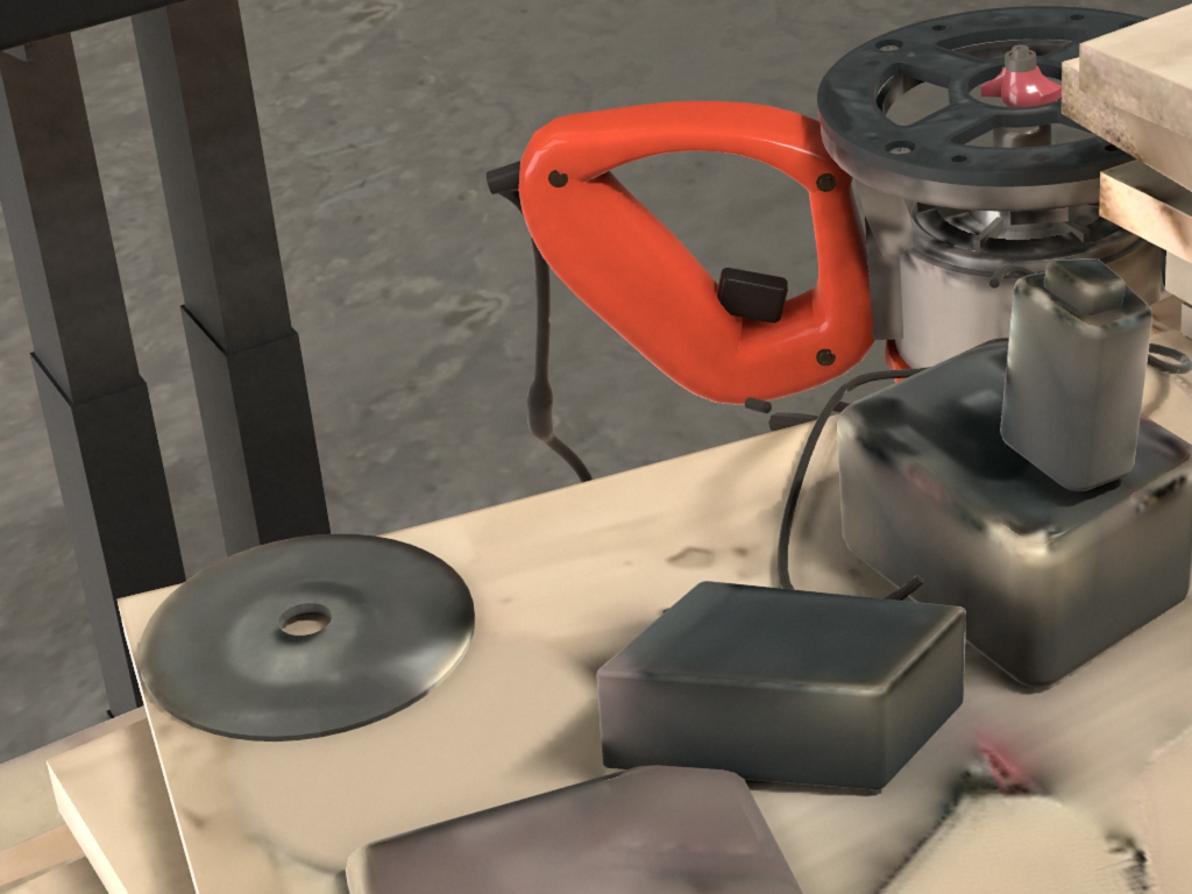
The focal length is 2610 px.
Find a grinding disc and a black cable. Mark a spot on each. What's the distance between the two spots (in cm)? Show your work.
Grinding disc: at (376, 605), depth ≈ 80.8 cm
Black cable: at (793, 419), depth ≈ 90.0 cm
Difference in the image plane ≈ 14.8 cm
Depth difference = 90.0 − 80.8 = 9.2 cm
Distance = √(difference in the image plane² + depth difference²) = √(14.8² + 9.2²) = 17.4 cm
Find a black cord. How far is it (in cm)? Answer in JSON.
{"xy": [541, 412], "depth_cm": 124.5}
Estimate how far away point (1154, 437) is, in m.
0.77
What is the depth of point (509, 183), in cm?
109.4
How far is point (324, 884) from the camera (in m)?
0.71
